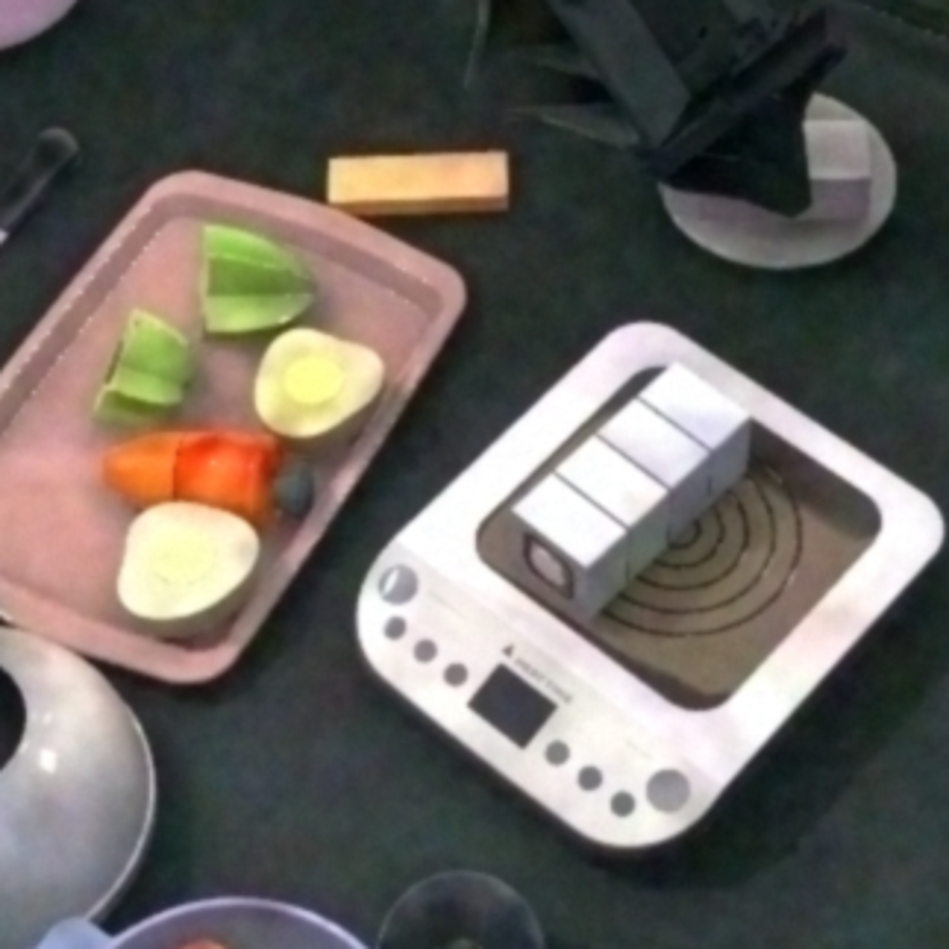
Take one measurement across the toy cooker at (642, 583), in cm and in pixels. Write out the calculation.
True size: about 15.6 cm
Edge pixels: (489, 447), (799, 722)
Size in pixels = sqrt((799 - 489)^2 + (722 - 447)^2) = 414 px
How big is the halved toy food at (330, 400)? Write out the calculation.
True size: about 4.8 cm
Edge pixels: (255, 376), (373, 415)
Size in pixels = sqrt((373 - 255)^2 + (415 - 376)^2) = 124 px
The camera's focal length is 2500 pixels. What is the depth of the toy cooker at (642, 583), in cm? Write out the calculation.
Depth = focal length * true size / size in pixels = 2500 * 15.6 / 414 = 94.2 cm
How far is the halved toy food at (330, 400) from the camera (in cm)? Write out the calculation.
Depth = focal length * true size / size in pixels = 2500 * 4.8 / 124 = 96.8 cm
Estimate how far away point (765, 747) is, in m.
0.857
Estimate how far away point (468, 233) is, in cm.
104.3
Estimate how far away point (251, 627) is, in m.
0.913
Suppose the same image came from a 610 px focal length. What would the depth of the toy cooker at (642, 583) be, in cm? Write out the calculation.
Depth = focal length * true size / size in pixels = 610 * 15.6 / 414 = 23.0 cm
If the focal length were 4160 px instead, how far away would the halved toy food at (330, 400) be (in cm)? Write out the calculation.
Depth = focal length * true size / size in pixels = 4160 * 4.8 / 124 = 161.0 cm
